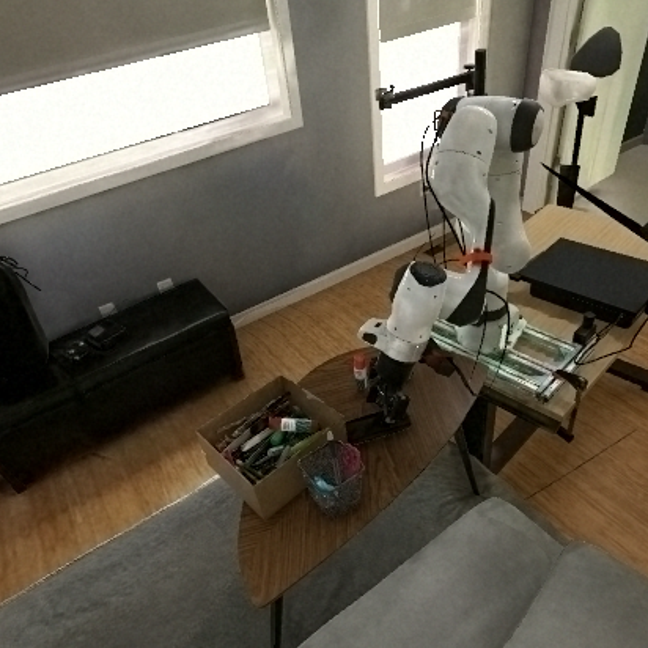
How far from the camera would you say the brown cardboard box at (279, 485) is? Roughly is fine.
99 cm

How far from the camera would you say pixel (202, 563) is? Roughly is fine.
146 cm

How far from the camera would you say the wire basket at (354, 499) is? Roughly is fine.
102 cm

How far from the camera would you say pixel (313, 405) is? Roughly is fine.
114 cm

